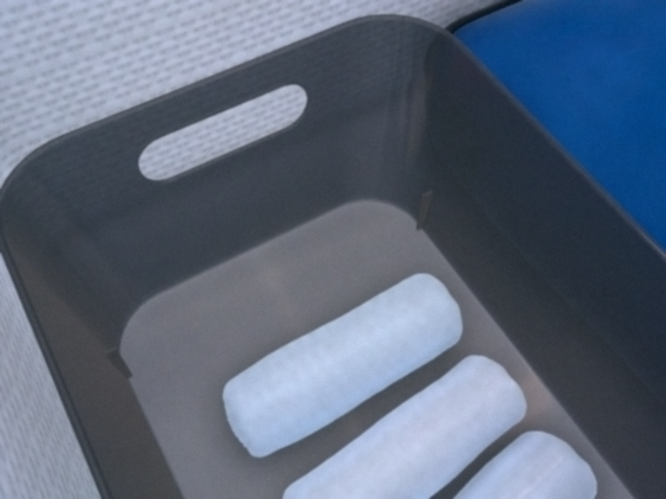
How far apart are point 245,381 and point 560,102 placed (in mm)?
134

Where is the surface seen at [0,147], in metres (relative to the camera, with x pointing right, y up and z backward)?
(-0.106, 0.032, -0.225)

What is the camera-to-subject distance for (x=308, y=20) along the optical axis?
25.3 centimetres

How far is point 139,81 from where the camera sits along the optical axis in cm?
23.5

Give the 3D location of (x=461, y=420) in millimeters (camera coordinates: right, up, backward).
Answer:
(37, -49, -203)

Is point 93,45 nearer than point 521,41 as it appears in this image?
Yes

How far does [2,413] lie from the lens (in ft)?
0.47

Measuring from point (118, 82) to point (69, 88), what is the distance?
0.051 ft

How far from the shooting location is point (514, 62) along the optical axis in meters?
0.24

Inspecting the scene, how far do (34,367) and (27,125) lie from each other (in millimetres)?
85

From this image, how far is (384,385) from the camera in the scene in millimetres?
221

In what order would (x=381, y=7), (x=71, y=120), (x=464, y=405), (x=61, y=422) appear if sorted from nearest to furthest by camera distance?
(x=61, y=422) → (x=464, y=405) → (x=71, y=120) → (x=381, y=7)

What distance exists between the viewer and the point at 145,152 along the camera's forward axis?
25.9cm

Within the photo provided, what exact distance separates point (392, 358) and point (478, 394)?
0.03 metres

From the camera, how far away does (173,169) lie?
27.3cm

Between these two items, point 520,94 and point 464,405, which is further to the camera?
point 520,94

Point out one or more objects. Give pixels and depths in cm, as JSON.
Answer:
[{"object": "white bandage roll", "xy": [301, 392], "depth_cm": 20.7}]

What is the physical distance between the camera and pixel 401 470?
0.19m
